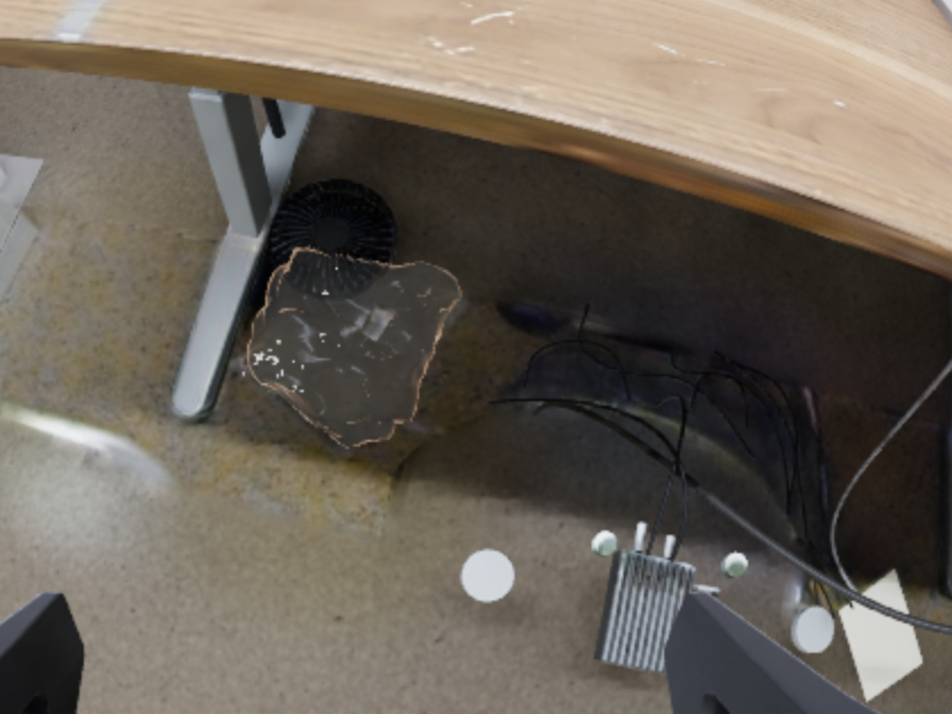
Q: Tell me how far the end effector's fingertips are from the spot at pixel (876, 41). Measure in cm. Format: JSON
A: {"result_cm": 41.0}
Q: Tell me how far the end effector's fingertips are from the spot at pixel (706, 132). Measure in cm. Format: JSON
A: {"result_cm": 27.1}
